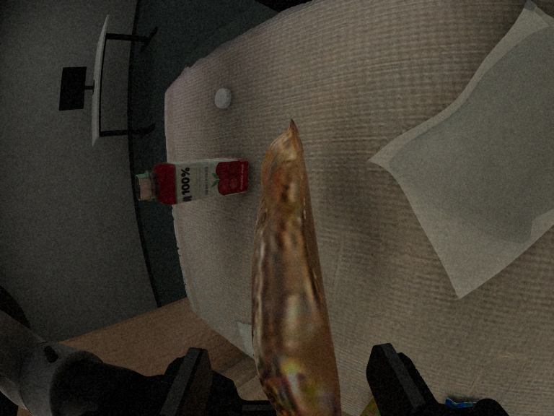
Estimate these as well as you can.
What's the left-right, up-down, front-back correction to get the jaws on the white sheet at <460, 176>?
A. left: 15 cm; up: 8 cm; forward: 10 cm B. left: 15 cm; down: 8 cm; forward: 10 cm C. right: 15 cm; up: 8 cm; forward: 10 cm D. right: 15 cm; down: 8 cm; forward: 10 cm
C
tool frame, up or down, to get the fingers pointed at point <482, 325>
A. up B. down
B
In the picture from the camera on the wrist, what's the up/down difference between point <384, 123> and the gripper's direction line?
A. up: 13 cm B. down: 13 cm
A
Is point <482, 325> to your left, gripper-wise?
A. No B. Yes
A
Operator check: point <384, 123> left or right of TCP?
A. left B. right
B
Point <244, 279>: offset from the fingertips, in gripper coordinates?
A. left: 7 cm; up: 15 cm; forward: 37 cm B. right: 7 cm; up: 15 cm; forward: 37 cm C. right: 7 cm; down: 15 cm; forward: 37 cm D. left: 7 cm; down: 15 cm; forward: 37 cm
D
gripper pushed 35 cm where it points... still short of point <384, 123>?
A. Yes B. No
B
